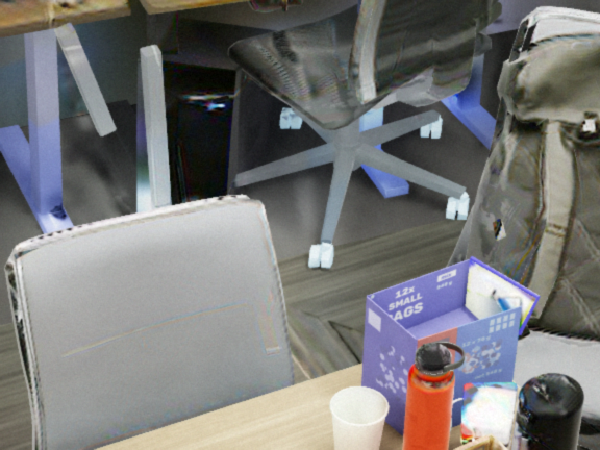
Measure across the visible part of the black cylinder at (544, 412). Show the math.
True span ≈ 10.4 cm
Edges: (516, 409), (581, 417)
Apparent span = sqrt((581 - 516)^2 + (417 - 409)^2) = 65 px
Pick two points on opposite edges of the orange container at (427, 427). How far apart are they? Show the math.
True span ≈ 7.2 cm
Edges: (406, 406), (452, 410)
Apparent span = sqrt((452 - 406)^2 + (410 - 406)^2) = 46 px
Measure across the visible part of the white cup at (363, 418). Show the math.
True span ≈ 8.5 cm
Edges: (332, 418), (385, 418)
Apparent span = 385 - 332 = 53 px
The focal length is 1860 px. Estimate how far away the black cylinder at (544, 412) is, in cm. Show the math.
Depth = focal length * true span / apparent span = 1860 * 10.4 / 65 = 297.6 cm
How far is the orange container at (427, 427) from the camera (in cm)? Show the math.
Depth = focal length * true span / apparent span = 1860 * 7.2 / 46 = 291.1 cm
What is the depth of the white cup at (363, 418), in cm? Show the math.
Depth = focal length * true span / apparent span = 1860 * 8.5 / 53 = 298.3 cm
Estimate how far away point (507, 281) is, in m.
3.096
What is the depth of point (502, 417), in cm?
297.1
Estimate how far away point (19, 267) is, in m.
2.949
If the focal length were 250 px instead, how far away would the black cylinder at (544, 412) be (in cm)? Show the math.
Depth = focal length * true span / apparent span = 250 * 10.4 / 65 = 40.0 cm
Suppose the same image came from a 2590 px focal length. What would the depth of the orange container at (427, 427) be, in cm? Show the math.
Depth = focal length * true span / apparent span = 2590 * 7.2 / 46 = 405.4 cm
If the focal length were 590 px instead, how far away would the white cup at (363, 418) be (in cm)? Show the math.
Depth = focal length * true span / apparent span = 590 * 8.5 / 53 = 94.6 cm
